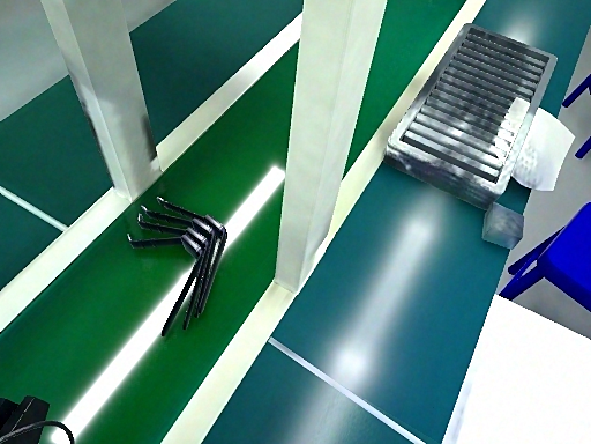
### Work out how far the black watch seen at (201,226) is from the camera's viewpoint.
Roughly 70.2 centimetres.

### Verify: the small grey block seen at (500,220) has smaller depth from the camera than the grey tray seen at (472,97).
Yes.

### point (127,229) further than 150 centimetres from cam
No.

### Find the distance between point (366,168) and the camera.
It's roughly 84.2 centimetres from the lens.

